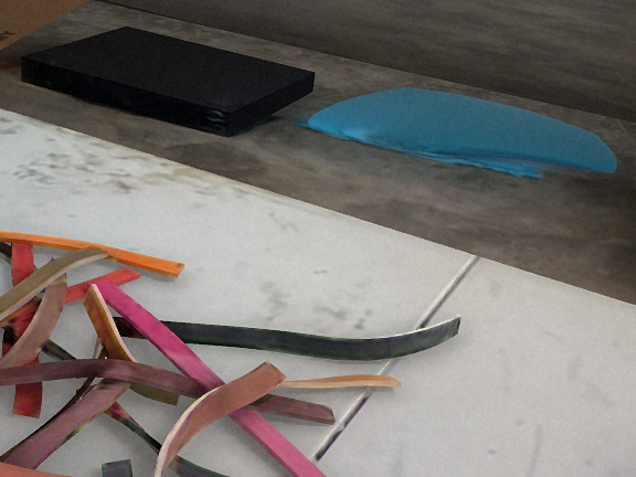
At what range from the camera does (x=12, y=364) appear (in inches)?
14.30

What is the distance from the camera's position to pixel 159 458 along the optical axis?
317mm

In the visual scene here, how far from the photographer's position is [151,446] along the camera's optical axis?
0.339 metres

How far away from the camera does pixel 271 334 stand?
41.2 centimetres

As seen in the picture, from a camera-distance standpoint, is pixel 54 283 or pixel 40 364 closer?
pixel 40 364

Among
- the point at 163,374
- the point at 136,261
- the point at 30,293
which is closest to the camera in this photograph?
the point at 163,374

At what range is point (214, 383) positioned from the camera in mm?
367

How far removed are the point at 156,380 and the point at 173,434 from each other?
0.035 metres

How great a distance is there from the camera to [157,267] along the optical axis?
44.5 centimetres

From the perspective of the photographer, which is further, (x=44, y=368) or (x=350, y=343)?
(x=350, y=343)

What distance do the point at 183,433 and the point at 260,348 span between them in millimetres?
79

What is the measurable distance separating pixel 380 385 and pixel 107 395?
0.332 feet

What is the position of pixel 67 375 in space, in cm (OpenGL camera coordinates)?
(-8.3, -4.5, -35.2)

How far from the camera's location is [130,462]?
0.331m

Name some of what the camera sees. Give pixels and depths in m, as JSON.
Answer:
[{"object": "reddish brown strip", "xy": [197, 419], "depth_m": 0.339}, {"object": "pink strip", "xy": [182, 353], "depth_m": 0.381}, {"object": "dark strip", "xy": [244, 337], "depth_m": 0.410}]

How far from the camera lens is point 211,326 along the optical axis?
0.411 metres

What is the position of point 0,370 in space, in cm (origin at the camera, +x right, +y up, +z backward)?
(-10.3, -4.3, -34.6)

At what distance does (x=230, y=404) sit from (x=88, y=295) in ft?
0.250
